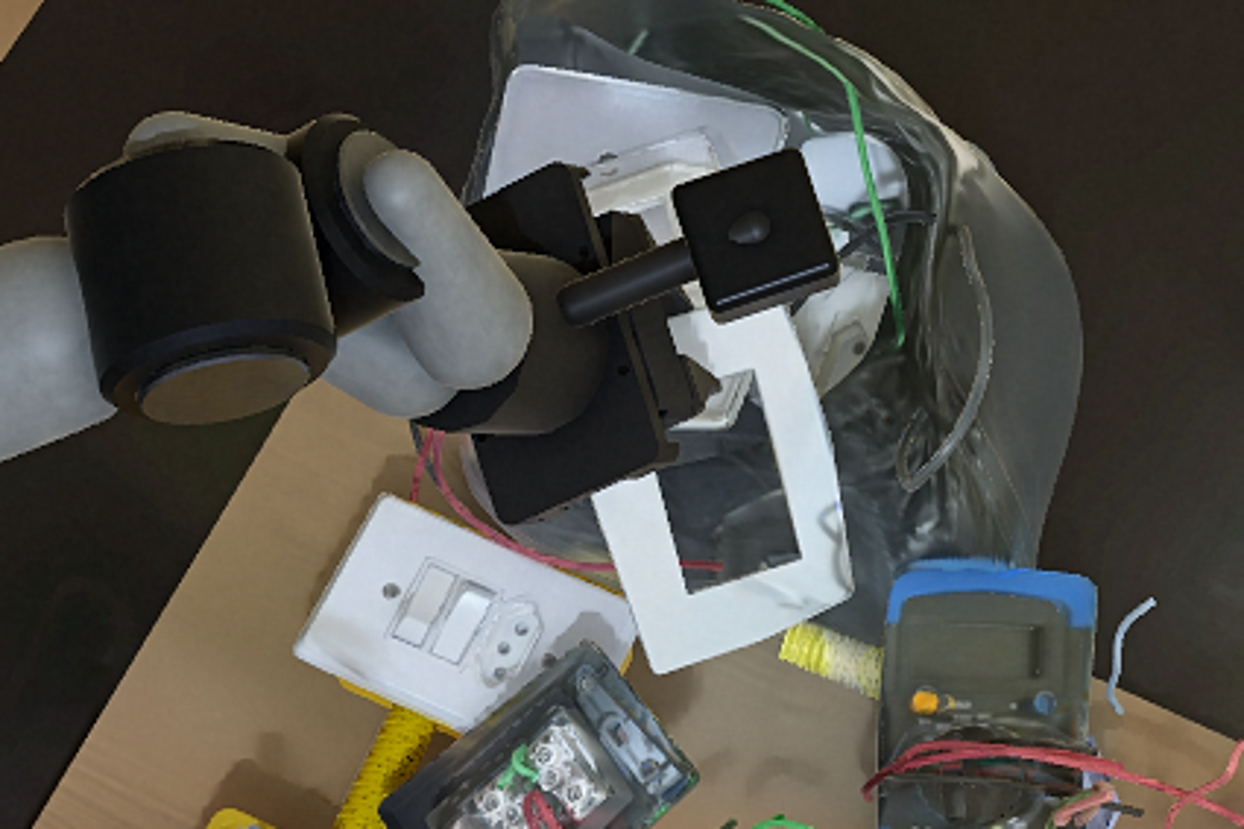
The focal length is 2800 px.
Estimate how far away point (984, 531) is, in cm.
101.6
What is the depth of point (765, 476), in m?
1.038
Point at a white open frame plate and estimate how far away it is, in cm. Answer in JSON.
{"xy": [809, 458], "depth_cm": 97.4}
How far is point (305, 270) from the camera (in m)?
0.740
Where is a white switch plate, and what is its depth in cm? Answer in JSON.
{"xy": [358, 593], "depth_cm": 102.7}
